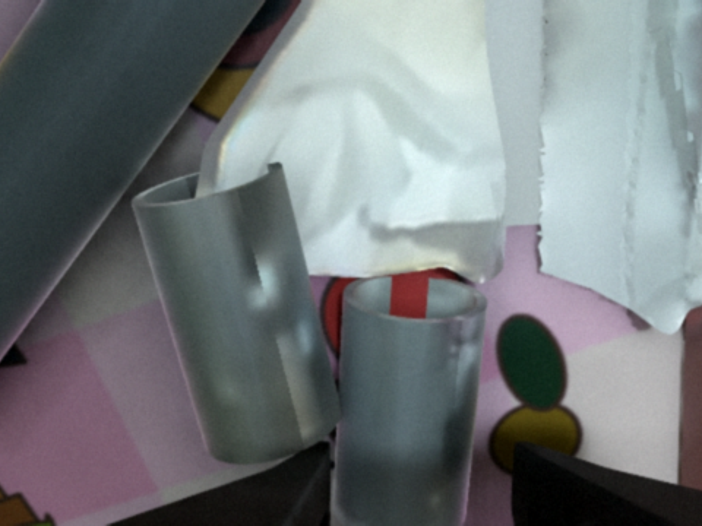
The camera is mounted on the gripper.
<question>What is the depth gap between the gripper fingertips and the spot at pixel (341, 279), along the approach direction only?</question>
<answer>0.012 m</answer>
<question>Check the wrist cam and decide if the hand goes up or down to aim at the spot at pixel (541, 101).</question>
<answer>up</answer>
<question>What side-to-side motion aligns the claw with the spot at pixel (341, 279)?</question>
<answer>left by 0.015 m</answer>
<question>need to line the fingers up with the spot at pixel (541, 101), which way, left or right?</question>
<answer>right</answer>
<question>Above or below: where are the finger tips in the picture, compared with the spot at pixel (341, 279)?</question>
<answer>below</answer>
